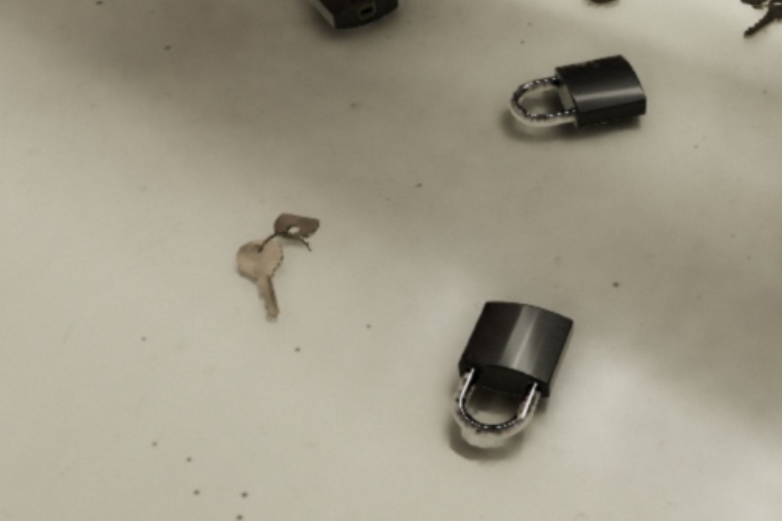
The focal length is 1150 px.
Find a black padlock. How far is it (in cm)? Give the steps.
Location: (604, 84)
Edge pixels: (510, 109), (639, 83)
Apparent size = √((639 - 510)² + (109 - 83)²) = 132 px
Physical size ≈ 5.3 cm
Distance = focal length × physical size / apparent size = 1150 × 5.3 / 132 = 46.2 cm
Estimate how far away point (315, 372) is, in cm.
39.0
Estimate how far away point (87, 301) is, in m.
0.41
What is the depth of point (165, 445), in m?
0.37
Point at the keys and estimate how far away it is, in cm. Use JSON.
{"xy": [263, 263], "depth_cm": 41.8}
